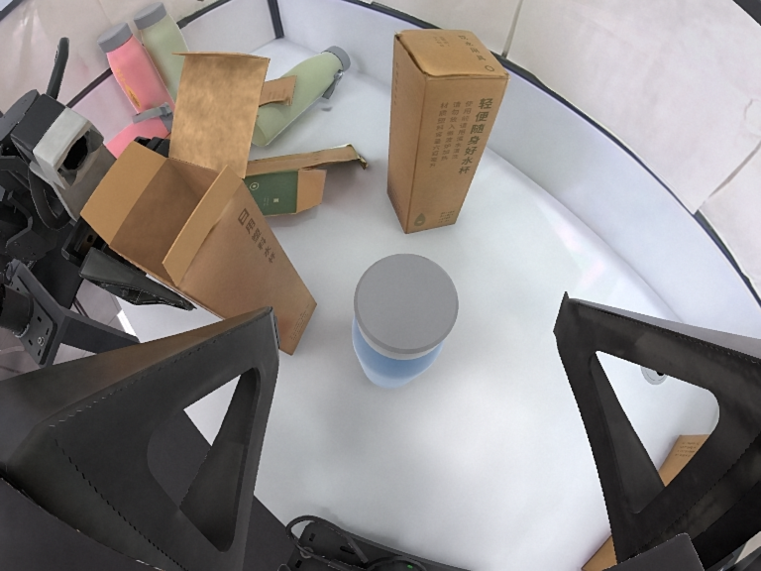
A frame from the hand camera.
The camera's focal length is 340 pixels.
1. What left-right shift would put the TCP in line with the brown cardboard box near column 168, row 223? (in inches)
left by 5.6 in
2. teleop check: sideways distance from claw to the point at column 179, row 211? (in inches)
left by 5.4 in
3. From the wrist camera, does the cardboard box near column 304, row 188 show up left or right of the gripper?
left
